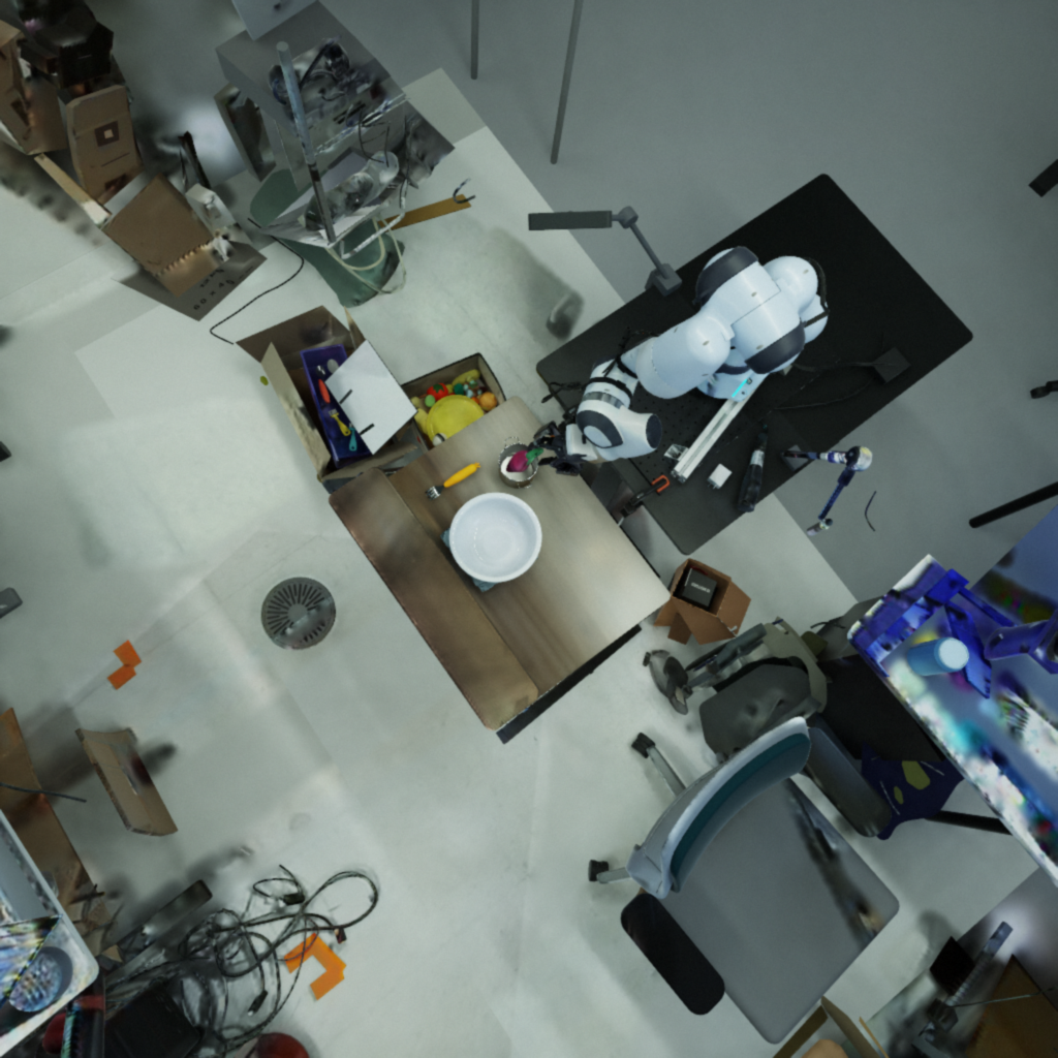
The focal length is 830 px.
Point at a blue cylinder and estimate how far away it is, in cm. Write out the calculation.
Position in the image: (942, 652)
Opposite edges: (907, 660), (968, 652)
Size in pixels = √((968 - 907)² + (660 - 652)²) = 62 px
Physical size ≈ 13.7 cm
Depth = focal length · physical size / size in pixels = 830 · 13.7 / 62 = 183.4 cm
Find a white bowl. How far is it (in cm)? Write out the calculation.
Position in the image: (477, 532)
Opposite edges: (449, 537), (541, 537)
Size in pixels = 541 - 449 = 92 px
Physical size ≈ 20.7 cm
Depth = focal length · physical size / size in pixels = 830 · 20.7 / 92 = 186.8 cm
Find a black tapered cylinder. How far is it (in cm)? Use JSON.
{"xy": [755, 479], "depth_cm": 197.9}
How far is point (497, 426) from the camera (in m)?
2.041
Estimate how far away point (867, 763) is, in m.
2.438
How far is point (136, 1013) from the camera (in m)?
2.065
